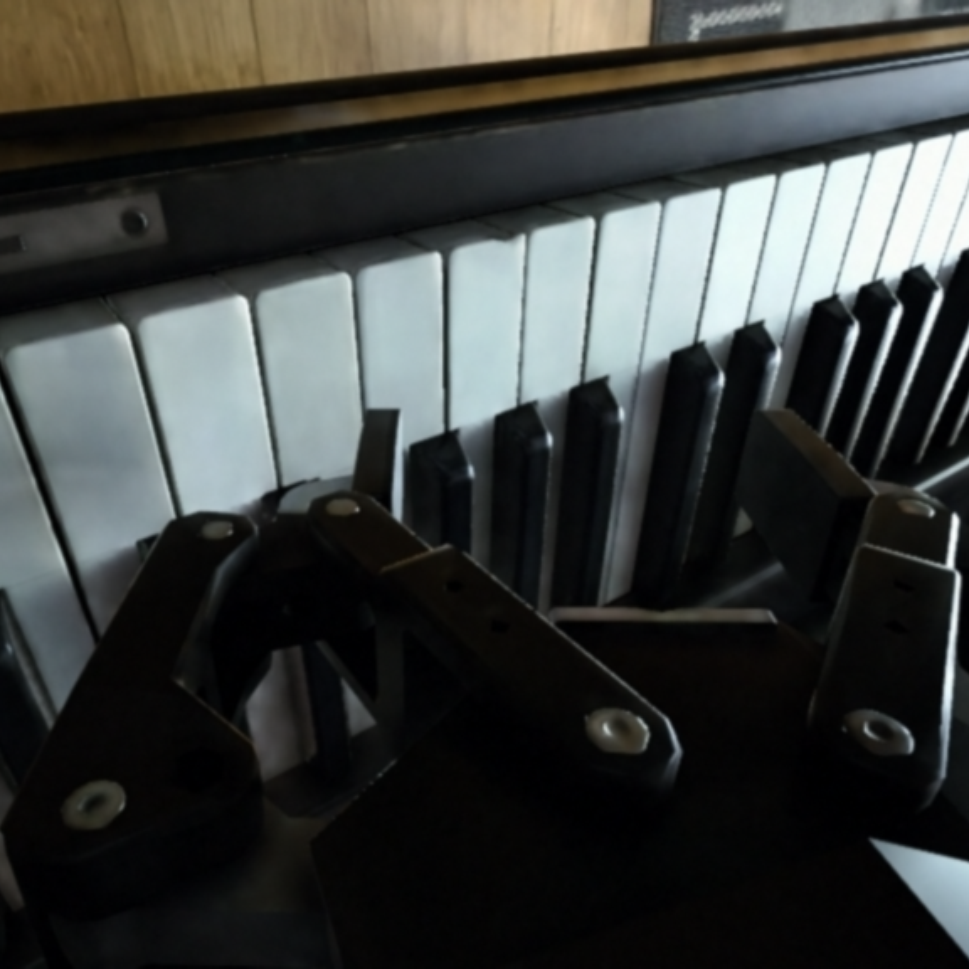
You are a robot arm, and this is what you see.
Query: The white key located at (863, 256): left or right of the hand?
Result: Should be right.
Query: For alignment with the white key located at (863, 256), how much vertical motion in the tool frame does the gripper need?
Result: Target offset 1.2 centimetres up.
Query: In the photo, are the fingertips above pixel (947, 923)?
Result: Yes.
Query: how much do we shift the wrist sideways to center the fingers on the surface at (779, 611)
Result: About 10.3 centimetres right.
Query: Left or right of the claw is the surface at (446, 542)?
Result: For the surface at (446, 542), it's left.
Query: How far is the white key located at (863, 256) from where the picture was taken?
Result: Somewhere near 27.0 centimetres.
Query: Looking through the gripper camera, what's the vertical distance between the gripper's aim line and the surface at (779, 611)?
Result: Looks like 10.9 centimetres down.
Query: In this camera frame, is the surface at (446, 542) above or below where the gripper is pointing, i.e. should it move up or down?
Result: It's down.
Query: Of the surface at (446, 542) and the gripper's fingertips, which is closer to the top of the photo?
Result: The gripper's fingertips are closer to the top edge than the surface at (446, 542).
